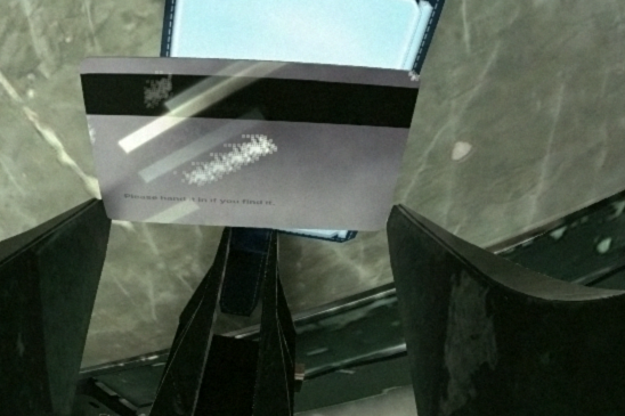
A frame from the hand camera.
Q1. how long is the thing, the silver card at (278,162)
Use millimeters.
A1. 86 millimetres

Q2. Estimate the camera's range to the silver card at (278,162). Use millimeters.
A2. 135 millimetres

